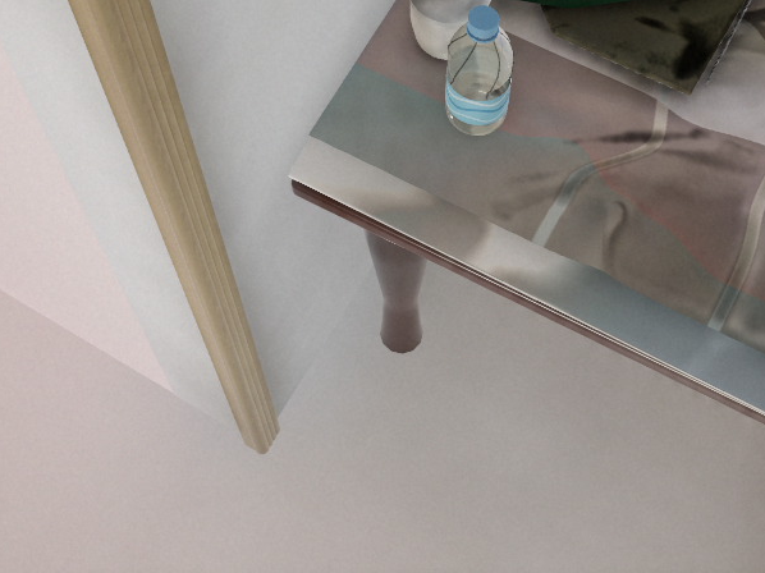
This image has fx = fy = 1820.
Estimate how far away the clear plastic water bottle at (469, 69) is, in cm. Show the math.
True span ≈ 6.8 cm
Endpoints: (446, 68), (511, 72)
Span in the image = √((511 - 446)² + (72 - 68)²) = 65 px
Distance from the camera = focal length × true span / span in the image = 1820 × 6.8 / 65 = 190.4 cm
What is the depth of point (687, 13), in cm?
202.4
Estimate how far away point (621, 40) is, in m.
2.018
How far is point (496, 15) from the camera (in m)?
1.809
